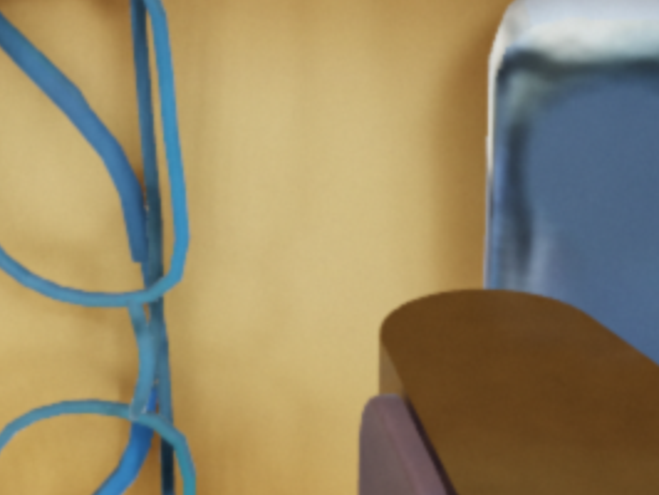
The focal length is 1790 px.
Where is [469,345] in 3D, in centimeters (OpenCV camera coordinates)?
(1.3, 0.9, 16.6)

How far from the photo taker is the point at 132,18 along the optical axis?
264mm

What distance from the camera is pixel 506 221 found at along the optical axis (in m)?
0.25

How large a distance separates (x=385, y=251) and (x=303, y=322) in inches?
0.74

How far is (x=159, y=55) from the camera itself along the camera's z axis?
25.8 cm

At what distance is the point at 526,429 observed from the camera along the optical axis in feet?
0.50

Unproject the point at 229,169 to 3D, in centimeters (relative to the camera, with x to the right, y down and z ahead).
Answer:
(-1.6, -1.2, 28.2)

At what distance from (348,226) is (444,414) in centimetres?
12.9

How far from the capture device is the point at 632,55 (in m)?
0.23

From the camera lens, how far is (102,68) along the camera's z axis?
10.97 inches

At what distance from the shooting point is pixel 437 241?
0.919 ft

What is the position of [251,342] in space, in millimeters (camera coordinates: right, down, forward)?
(-13, 16, 293)

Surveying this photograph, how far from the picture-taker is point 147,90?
0.886ft

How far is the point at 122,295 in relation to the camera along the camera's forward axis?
0.28 meters
